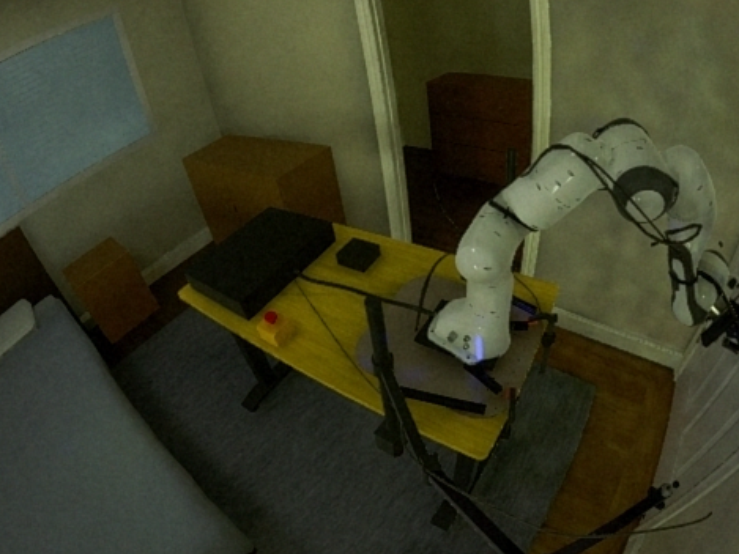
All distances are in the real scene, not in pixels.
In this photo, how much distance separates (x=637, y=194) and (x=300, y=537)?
1.61m

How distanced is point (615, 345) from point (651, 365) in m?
0.24

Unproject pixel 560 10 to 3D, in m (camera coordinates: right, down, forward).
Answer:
(0.725, -0.951, 1.112)

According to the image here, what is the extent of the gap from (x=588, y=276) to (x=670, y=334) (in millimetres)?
550

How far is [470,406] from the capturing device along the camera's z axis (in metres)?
0.89

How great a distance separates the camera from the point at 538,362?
1.88 m

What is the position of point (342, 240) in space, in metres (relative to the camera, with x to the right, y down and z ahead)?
(-0.103, -0.142, 1.524)

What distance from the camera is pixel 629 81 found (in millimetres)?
1122

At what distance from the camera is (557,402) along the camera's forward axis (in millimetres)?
1692

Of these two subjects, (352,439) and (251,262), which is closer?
(251,262)

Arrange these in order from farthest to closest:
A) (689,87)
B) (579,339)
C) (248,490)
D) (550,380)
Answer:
(579,339) → (550,380) → (248,490) → (689,87)

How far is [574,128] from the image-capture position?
1381mm

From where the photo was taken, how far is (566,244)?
172.9cm

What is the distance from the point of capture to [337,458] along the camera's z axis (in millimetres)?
1645

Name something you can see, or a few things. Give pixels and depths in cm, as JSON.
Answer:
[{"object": "small computer", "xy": [369, 254], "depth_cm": 135.0}, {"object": "large flat black box", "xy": [254, 251], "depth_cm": 139.2}, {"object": "emergency stop button", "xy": [278, 334], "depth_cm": 112.2}]

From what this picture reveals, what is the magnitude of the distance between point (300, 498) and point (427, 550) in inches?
22.76

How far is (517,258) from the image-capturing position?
98.89 inches

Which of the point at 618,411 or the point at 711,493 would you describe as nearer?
the point at 711,493
